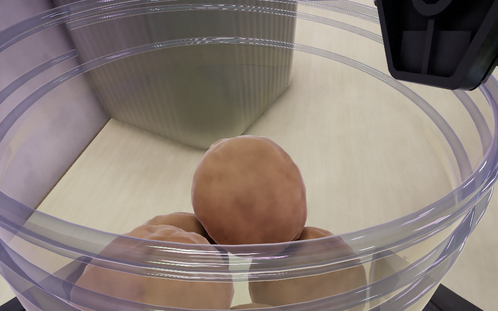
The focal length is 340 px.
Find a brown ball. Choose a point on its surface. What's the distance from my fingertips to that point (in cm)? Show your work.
Where the fingertips would meet: at (232, 271), depth ≈ 9.8 cm
Brown ball: at (262, 210), depth ≈ 8.8 cm
Forward = object depth − fingertip depth = 8.8 − 9.8 = -1.0 cm
Right of the fingertips ≈ 0.8 cm
Down from the fingertips ≈ -1.9 cm
Distance = √(forward² + right² + down²) = √((-1.0)² + 0.8² + (-1.9)²) = 2.3 cm
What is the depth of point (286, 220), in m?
0.09
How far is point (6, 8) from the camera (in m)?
0.25
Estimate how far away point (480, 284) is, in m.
0.20
